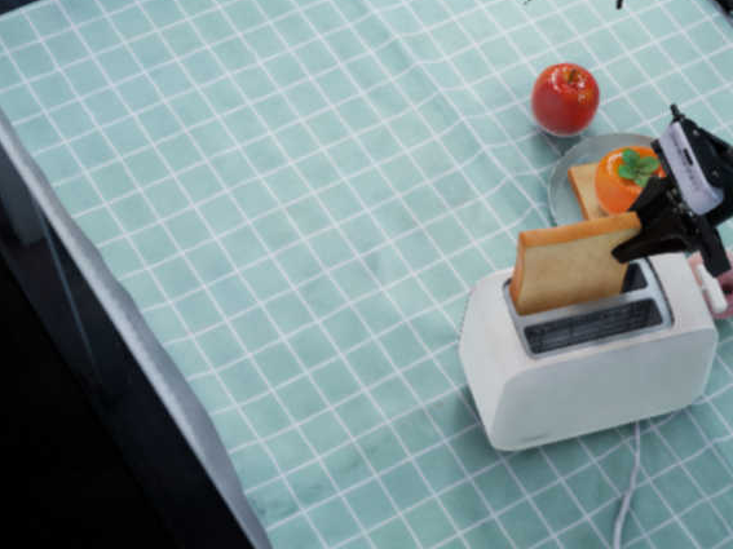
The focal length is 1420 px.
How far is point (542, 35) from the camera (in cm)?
167.1
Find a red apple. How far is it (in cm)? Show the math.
Position in the image: (566, 87)
Opposite edges: (564, 63), (564, 136)
Size in pixels = 136 - 63 = 73 px
Actual size ≈ 7.9 cm
Distance from the camera = focal length * actual size / size in pixels = 1420 * 7.9 / 73 = 153.7 cm
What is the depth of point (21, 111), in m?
1.53
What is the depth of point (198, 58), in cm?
159.4
